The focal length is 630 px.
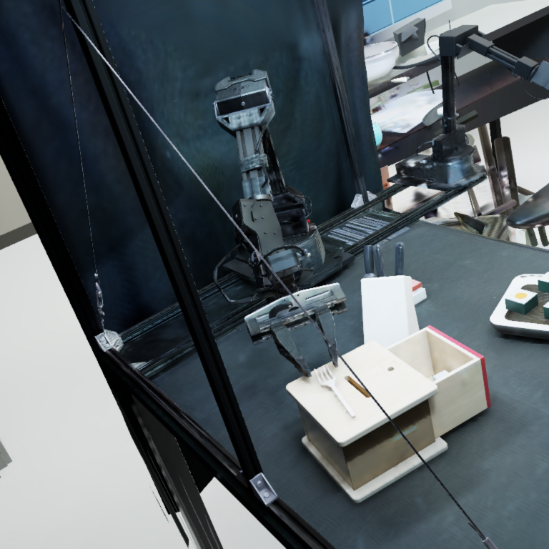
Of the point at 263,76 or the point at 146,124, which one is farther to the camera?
the point at 146,124

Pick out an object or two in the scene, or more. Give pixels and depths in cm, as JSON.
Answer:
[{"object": "toy fork", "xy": [338, 394], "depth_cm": 81.7}]

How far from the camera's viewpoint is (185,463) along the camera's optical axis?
1.430m

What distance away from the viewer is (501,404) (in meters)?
0.885

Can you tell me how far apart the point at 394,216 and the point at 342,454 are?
34.34 inches

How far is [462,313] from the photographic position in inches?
43.59

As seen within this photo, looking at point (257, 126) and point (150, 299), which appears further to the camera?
point (150, 299)

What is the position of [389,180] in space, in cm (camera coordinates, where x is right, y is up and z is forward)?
(31.2, 25.6, 170.9)

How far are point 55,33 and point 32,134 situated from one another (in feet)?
0.605

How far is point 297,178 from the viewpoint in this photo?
1.546m

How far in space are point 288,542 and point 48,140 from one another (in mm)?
828

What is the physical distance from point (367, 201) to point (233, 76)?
18.64 inches

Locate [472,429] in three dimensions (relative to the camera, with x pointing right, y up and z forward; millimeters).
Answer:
(271, -212, 859)

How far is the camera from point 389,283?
3.317ft

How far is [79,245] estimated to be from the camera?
125.3cm

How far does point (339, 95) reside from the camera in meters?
1.496

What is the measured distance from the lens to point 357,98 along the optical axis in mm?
1687

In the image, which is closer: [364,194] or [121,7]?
[121,7]
